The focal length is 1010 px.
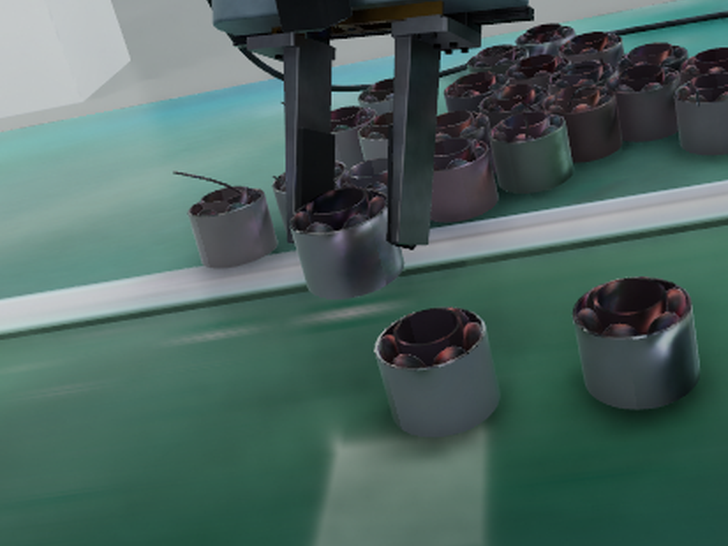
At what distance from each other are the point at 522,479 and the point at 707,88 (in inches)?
11.45

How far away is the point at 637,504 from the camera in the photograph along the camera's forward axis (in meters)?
0.341

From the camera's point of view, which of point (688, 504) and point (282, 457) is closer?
point (688, 504)

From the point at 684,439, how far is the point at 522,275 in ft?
0.492

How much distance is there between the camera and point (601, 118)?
0.585m

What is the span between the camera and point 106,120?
944 millimetres

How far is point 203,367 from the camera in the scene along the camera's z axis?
1.619 ft

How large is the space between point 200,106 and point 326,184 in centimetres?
46.9

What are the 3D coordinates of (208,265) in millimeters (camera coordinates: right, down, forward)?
(-88, -5, 580)

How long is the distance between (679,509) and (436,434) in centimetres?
10.0

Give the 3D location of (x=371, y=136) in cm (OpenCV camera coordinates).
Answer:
(0.4, -8.5, 62.7)

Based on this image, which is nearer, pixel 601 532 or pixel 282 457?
pixel 601 532

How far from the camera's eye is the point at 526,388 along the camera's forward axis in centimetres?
41.4

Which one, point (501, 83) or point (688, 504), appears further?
point (501, 83)

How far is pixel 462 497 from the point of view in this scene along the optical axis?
1.200 ft

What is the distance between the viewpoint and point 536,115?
58.6 centimetres

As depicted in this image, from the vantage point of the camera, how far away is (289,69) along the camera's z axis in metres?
0.459
